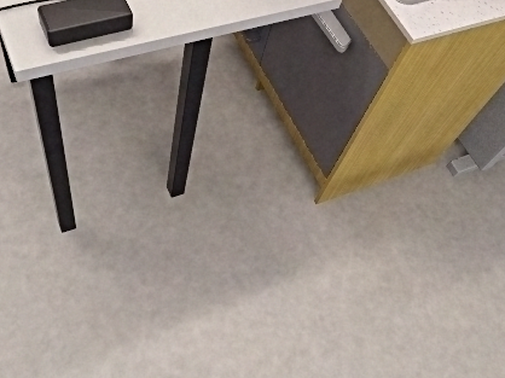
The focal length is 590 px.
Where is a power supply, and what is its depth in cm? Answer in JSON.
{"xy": [97, 21], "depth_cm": 86.7}
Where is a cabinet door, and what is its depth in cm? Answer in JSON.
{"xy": [326, 65], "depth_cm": 127.0}
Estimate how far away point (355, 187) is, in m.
1.522
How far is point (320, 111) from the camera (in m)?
1.349
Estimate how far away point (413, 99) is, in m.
1.203
